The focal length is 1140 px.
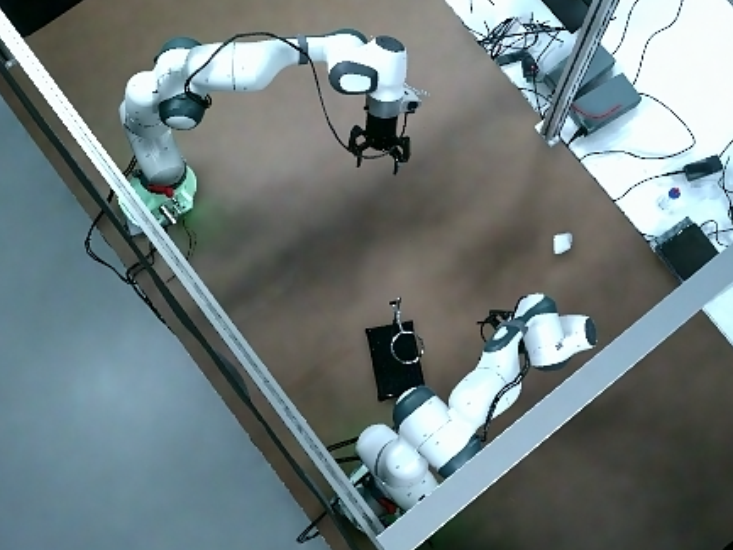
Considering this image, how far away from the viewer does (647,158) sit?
329.0cm

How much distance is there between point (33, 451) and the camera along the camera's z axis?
3.814 m

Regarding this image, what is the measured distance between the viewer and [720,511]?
3079 millimetres

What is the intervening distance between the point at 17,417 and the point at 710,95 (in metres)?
2.465

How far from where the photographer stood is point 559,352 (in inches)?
103.86

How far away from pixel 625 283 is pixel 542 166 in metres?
0.422

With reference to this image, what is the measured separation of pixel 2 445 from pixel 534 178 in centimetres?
195.7

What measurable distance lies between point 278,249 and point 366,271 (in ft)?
0.850

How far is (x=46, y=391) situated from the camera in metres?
3.866

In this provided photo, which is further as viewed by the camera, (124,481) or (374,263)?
(124,481)

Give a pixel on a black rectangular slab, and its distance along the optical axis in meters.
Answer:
(385,354), 3.161 meters

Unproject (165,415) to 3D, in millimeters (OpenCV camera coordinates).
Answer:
(-675, 471, 3850)

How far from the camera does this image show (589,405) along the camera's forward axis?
3152 millimetres

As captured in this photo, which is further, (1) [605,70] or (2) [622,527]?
(1) [605,70]

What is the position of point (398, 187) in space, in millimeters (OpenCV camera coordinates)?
(94, -257, 3313)

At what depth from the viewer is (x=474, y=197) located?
10.855ft

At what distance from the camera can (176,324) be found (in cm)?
319.7
